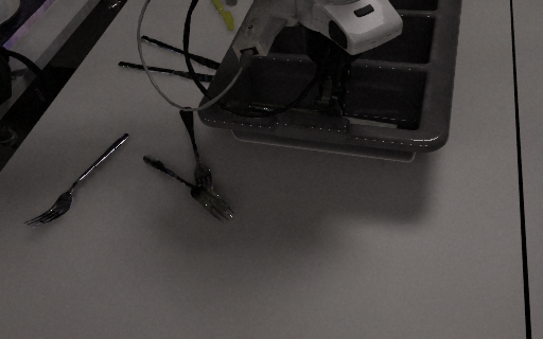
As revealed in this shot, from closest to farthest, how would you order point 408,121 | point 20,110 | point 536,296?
point 536,296, point 408,121, point 20,110

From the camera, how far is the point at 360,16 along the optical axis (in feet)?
1.748

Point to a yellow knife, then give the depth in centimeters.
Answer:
(216, 2), 103.5 centimeters

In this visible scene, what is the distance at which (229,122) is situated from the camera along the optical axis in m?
0.674

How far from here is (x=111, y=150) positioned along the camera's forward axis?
80.0 centimetres

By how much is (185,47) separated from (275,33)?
10.5 centimetres

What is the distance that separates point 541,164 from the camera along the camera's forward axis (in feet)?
2.263

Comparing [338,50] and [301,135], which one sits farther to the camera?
[301,135]

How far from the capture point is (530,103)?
763 millimetres

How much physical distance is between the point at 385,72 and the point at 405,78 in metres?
0.028

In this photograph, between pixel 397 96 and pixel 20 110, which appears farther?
pixel 20 110

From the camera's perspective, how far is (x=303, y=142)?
27.70 inches

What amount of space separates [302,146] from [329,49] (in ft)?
0.564

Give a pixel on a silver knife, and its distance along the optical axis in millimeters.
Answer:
(159, 71), 918 millimeters

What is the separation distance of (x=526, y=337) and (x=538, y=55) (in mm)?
471

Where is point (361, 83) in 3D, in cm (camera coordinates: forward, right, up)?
(73.1, 12.6, 12.1)

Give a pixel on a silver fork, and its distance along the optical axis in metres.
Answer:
(62, 201), 0.749 metres

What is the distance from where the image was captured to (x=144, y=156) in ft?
2.589

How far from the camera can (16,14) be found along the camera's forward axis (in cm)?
101.5

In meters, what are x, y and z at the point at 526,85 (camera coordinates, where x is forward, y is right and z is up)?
(0.788, 0.387, 0.128)
